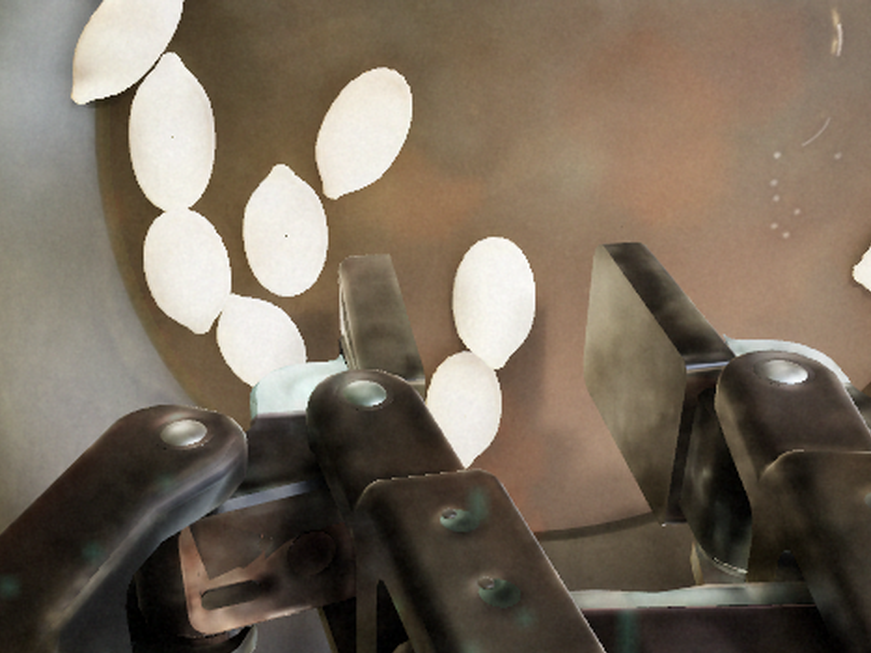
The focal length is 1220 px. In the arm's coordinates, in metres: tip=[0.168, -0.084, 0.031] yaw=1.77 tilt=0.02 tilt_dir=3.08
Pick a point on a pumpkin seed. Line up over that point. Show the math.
Pumpkin seed: pixel (489, 301)
Where the gripper would land: (452, 241)
Gap right in the image ≈ 0.005 m
Gap up in the image ≈ -0.009 m
Image right, in the arm's axes = (cos(yaw), sin(yaw)) = (cos(1.77), sin(1.77)) = (-0.198, 0.980)
Image up, in the arm's axes = (-sin(yaw), cos(yaw)) = (-0.980, -0.198)
Move = gap right · image right + gap up · image up = 0.005 · (-0.198, 0.980) + (-0.009) · (-0.980, -0.198) = (0.008, 0.007) m
Goal = tip + move = (0.168, -0.084) + (0.008, 0.007) = (0.176, -0.077) m
Distance to move = √(0.008² + 0.007²) = 0.011 m
Already lined up (within 0.02 m)? 0.011 < 0.02, so yes
